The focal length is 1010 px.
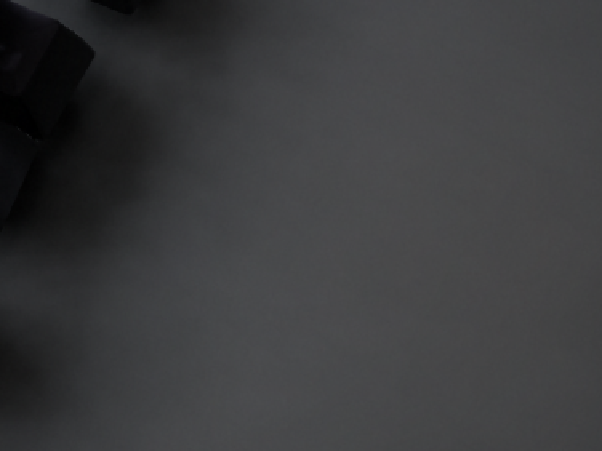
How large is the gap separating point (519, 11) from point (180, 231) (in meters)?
0.069

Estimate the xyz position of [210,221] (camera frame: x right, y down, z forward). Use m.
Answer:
(-0.014, -0.001, 0.154)

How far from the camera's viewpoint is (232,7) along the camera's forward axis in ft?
0.551

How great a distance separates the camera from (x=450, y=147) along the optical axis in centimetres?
16.3

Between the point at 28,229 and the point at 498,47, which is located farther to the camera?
the point at 498,47

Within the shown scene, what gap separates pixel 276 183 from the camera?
158mm

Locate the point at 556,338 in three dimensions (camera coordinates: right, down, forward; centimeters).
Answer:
(3.8, 1.7, 15.4)

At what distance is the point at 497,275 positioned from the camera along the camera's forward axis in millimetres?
156

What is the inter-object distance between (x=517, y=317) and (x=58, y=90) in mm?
77

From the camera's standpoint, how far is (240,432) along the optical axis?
14.3 centimetres

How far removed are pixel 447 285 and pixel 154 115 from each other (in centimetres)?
5.3

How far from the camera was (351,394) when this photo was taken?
147 mm

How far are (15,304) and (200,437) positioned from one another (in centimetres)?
3.4

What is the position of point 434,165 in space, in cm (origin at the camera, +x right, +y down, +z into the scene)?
(2.1, -0.9, 16.2)

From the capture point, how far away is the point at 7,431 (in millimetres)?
139

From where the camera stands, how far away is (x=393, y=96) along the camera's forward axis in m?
0.165

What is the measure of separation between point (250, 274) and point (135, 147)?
0.027 meters

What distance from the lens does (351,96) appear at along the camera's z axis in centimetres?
16.4

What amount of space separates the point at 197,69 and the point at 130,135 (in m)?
0.016
